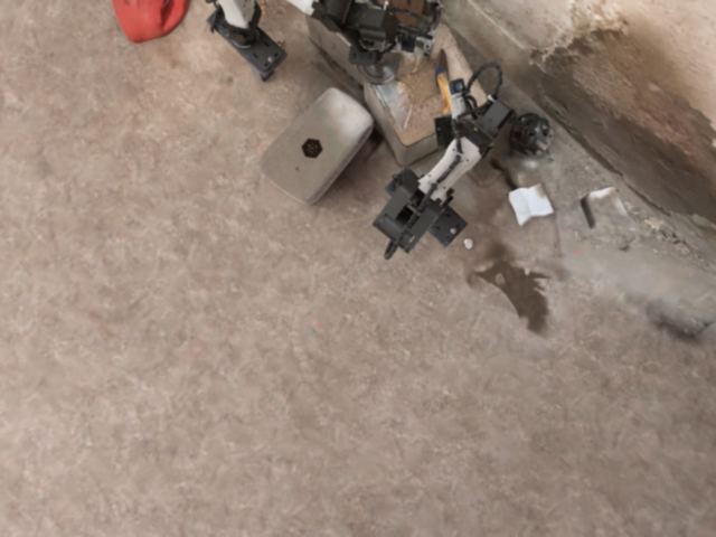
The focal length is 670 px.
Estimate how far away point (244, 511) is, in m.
1.881
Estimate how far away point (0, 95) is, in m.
1.968
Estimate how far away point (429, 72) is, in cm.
166.8
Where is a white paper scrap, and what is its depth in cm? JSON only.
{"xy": [526, 209], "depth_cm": 189.9}
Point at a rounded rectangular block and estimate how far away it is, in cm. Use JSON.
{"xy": [320, 130], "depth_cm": 182.5}
